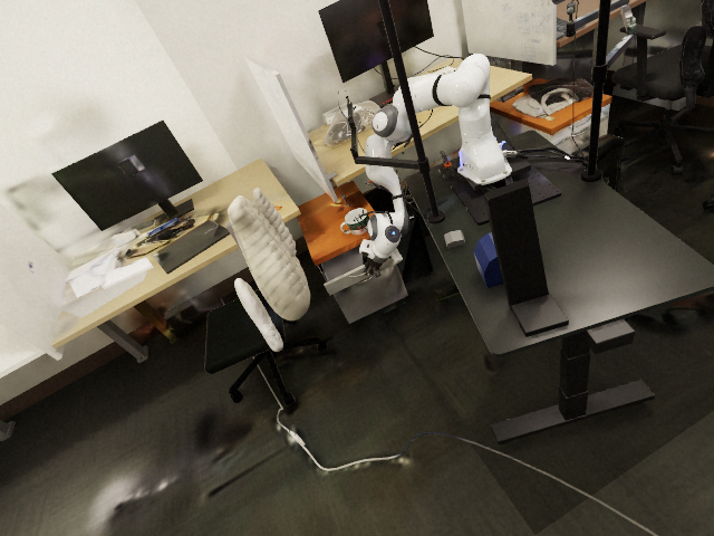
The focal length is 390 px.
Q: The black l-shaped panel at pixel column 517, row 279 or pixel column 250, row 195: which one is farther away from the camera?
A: pixel column 250, row 195
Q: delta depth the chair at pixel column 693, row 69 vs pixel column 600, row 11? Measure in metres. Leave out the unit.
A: 0.91
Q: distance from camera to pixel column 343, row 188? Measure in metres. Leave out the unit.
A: 2.34
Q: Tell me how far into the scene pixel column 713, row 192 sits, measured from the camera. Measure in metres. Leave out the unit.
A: 2.15
